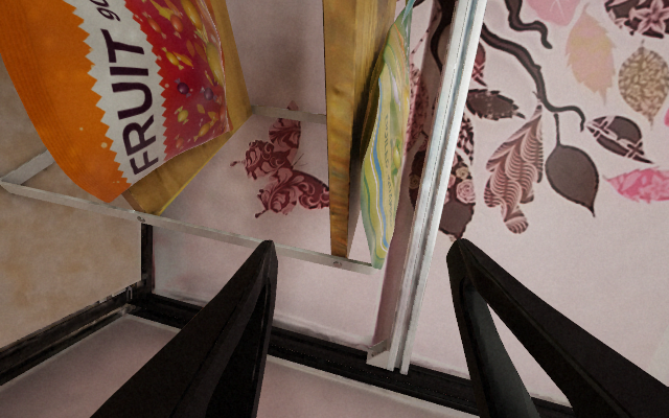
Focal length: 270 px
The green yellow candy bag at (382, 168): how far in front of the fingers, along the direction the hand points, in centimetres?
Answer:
6.5 cm
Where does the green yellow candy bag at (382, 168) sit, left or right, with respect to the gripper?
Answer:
right
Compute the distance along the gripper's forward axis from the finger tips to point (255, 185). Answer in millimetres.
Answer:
281 mm
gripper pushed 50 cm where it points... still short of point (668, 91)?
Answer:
no
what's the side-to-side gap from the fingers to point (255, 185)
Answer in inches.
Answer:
left by 5.5 in
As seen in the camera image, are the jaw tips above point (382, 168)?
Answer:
no
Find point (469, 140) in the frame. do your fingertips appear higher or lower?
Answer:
lower
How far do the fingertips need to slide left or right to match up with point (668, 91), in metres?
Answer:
right by 0.363 m
